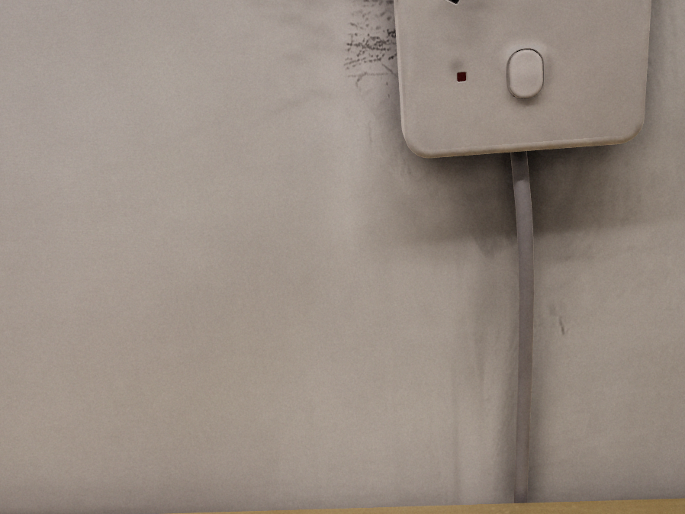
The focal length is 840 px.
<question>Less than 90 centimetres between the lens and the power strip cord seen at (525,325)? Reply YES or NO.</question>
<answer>YES</answer>
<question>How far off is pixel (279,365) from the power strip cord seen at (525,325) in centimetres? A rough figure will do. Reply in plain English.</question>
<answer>approx 11 centimetres</answer>
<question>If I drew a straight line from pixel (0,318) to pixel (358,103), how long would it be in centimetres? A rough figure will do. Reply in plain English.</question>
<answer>Estimated: 19 centimetres.</answer>
